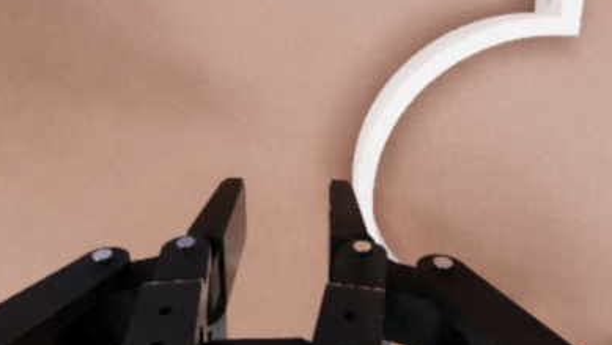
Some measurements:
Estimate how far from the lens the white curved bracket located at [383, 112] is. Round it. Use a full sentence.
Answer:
The distance from the camera to the white curved bracket located at [383, 112] is 22 centimetres.
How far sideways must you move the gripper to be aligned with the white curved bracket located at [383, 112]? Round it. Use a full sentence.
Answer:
The horizontal offset in the image from the tool tip to the white curved bracket located at [383, 112] is 4 centimetres to the right.
